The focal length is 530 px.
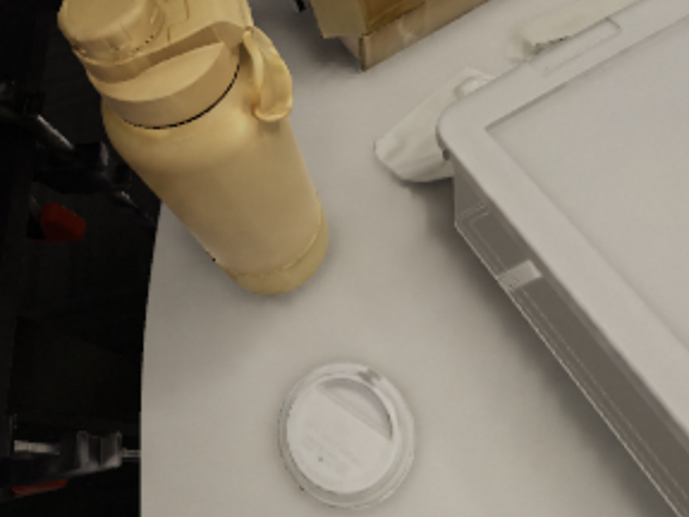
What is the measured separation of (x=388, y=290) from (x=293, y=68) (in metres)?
0.241

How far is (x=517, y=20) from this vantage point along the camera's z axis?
1.582ft

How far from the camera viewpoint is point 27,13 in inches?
14.02

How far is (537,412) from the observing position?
37.1 cm

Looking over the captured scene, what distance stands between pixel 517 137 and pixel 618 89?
0.208ft

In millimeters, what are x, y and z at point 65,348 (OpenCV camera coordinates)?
(-296, 89, 532)

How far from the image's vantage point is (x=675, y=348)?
0.848 ft

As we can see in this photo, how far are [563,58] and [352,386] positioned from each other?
246 mm

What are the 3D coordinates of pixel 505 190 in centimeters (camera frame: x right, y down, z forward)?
(8.3, -4.0, 29.2)

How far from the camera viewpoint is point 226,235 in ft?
1.001

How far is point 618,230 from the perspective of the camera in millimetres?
284

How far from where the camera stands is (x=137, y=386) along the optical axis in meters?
0.679

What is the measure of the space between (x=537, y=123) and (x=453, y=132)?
0.048 metres

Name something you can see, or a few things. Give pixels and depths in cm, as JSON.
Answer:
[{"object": "tan bottle", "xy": [233, 168], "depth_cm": 24.6}]

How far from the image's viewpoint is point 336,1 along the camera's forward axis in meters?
0.410
